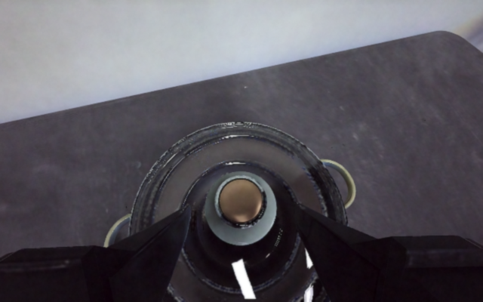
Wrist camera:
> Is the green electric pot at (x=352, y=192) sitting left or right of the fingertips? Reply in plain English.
Pretty sure it's right.
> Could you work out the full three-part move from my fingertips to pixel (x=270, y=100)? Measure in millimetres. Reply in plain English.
About 80mm to the right, 96mm up and 353mm forward.
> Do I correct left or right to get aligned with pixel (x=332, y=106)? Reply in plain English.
Looks like right.
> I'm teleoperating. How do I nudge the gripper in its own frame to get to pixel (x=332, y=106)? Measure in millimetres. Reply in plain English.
Using the gripper's own axes, the move from the fingertips to pixel (x=332, y=106) is 229mm to the right, 79mm up and 337mm forward.
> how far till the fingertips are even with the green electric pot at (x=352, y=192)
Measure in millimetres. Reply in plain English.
92mm in the pointing direction.
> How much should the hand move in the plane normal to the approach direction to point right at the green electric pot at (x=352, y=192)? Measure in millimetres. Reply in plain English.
In the tool frame, pointing the fingers straight at the green electric pot at (x=352, y=192) calls for a shift of 141mm to the right and 31mm down.
